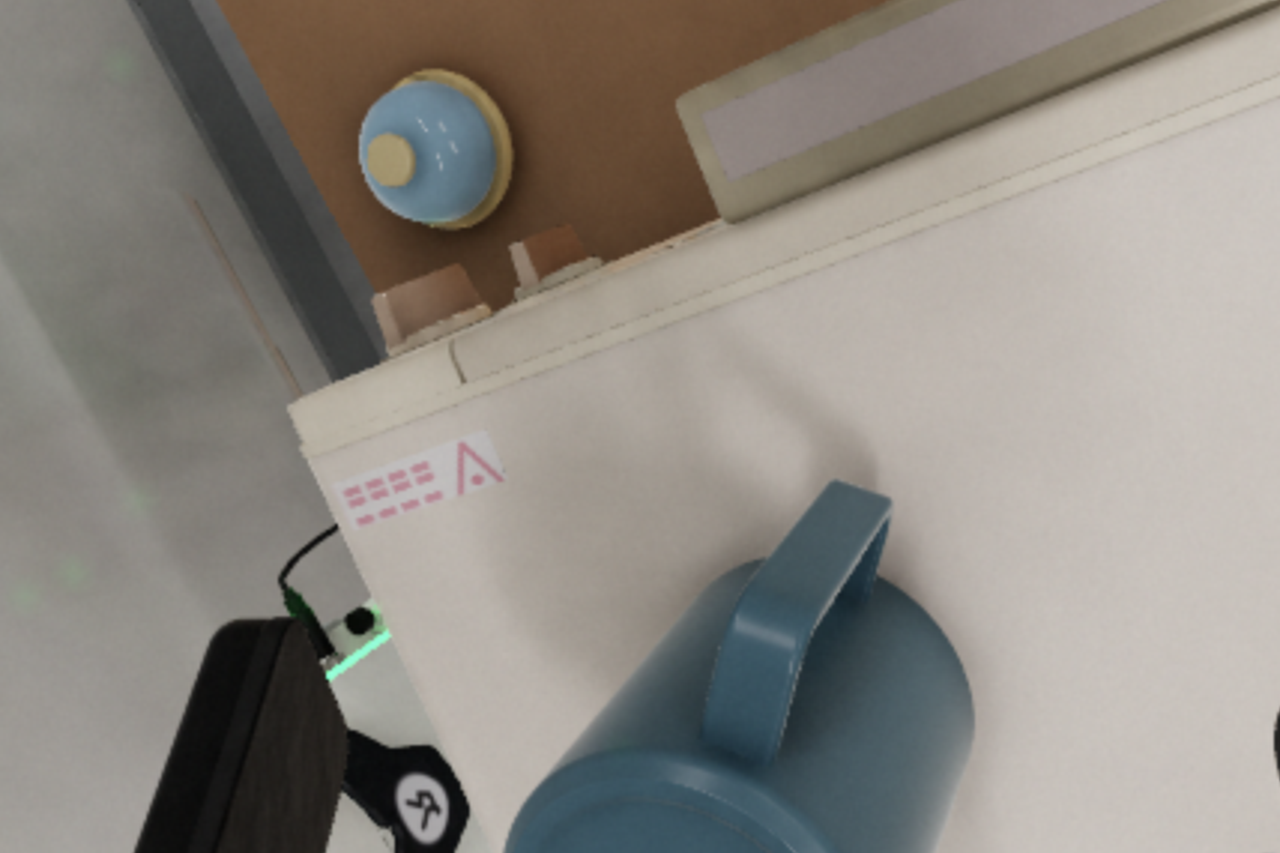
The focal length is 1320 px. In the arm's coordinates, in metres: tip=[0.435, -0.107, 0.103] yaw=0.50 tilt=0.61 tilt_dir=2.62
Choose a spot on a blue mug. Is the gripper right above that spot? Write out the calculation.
Blue mug: at (847, 761)
Spot straight below the gripper: (1068, 253)
Gap right in the picture ≈ -0.027 m
Gap up in the picture ≈ -0.090 m
Picture right, in the arm's axes = (cos(yaw), sin(yaw)) = (cos(0.50), sin(0.50)) = (0.878, 0.479)
Picture up, in the arm's axes = (-sin(yaw), cos(yaw)) = (-0.479, 0.878)
Move = gap right × picture right + gap up × picture up = -0.027 × (0.878, 0.479) + (-0.090) × (-0.479, 0.878) = (0.019, -0.092) m
Goal = tip + move = (0.435, -0.107) + (0.019, -0.092) = (0.454, -0.199) m
Length of the move = √(0.019² + (-0.092)²) = 0.094 m
Lined up (within 0.02 m)? 0.094 ≥ 0.02, so no
